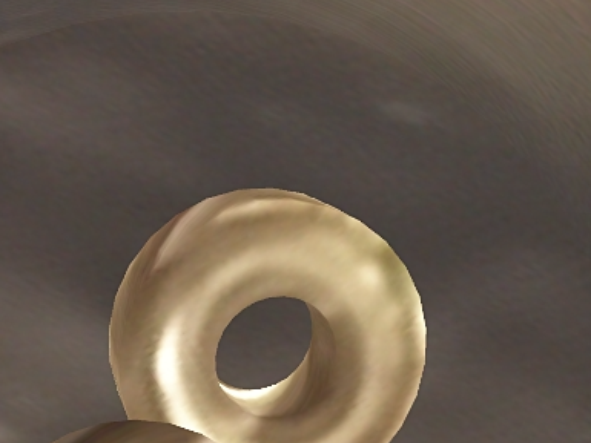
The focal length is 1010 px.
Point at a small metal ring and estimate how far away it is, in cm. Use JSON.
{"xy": [353, 388], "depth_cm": 12.9}
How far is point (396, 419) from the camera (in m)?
0.131
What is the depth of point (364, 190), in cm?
13.5
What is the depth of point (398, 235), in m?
0.138
